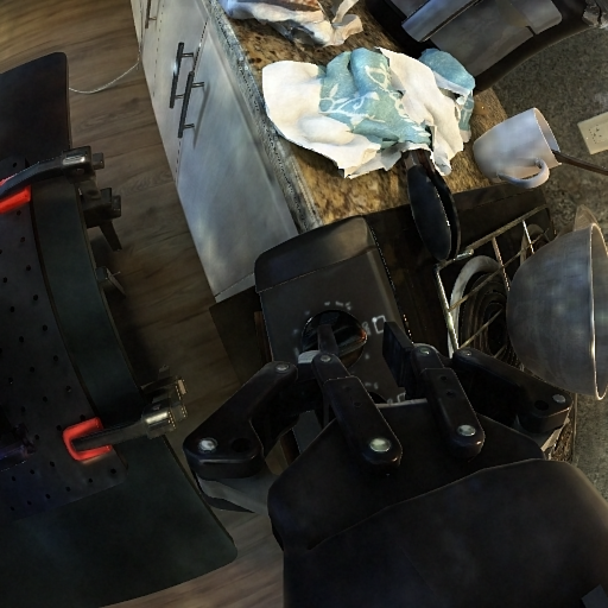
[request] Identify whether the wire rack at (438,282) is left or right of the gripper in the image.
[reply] Right.
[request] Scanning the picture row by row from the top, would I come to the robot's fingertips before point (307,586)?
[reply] Yes.
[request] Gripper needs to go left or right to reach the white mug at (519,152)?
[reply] Right.
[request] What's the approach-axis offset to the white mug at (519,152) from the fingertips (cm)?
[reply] 19.2 cm.
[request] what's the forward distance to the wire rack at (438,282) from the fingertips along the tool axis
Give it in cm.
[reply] 9.5 cm.
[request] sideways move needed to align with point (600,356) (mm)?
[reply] Right 363 mm.
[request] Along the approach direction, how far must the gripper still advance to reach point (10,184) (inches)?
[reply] 0.8 in.
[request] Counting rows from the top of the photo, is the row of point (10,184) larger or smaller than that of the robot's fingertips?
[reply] Smaller.
